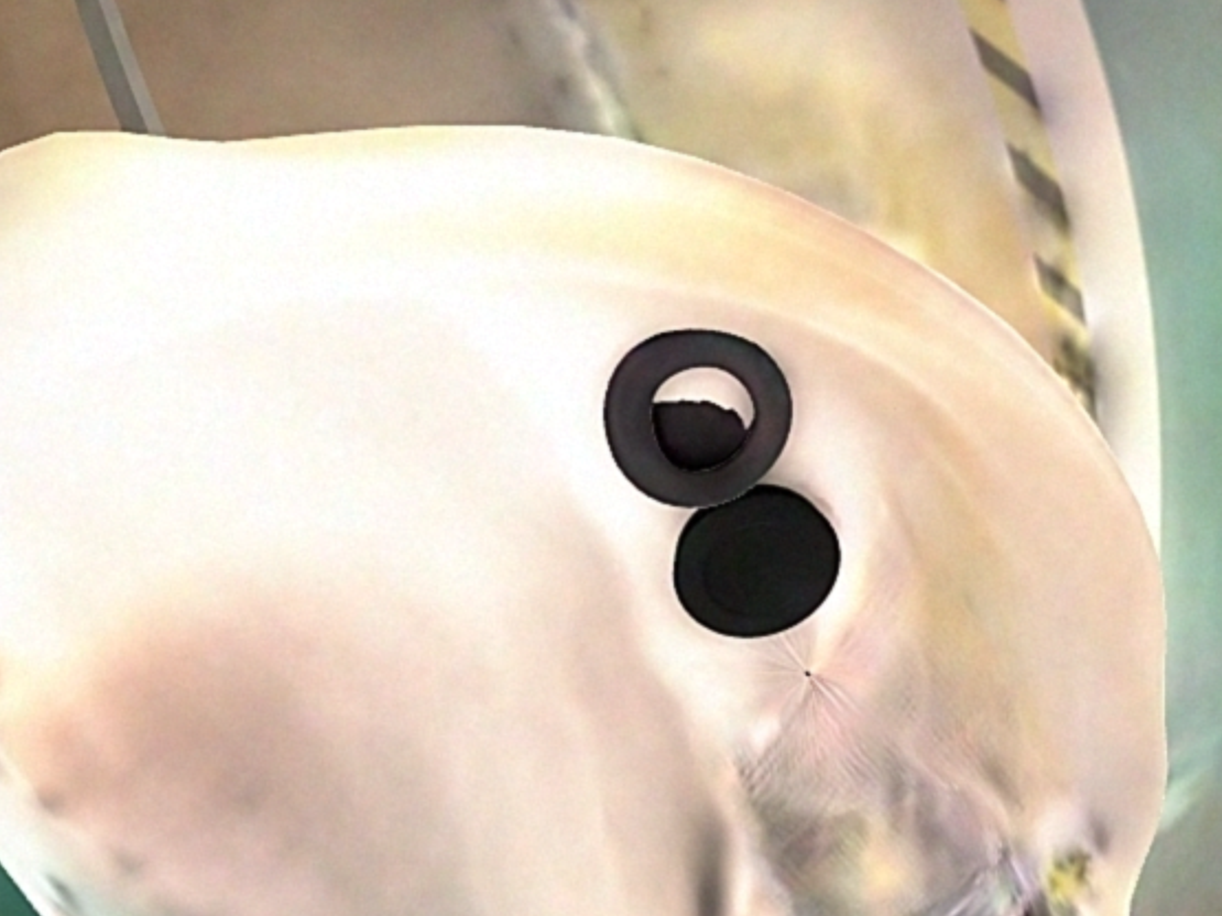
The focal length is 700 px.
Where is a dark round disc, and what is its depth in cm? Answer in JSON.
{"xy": [773, 558], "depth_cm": 37.5}
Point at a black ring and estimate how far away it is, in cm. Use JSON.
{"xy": [659, 448], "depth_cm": 34.5}
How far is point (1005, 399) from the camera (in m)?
0.222
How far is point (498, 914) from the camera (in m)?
0.243
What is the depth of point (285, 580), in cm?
20.9
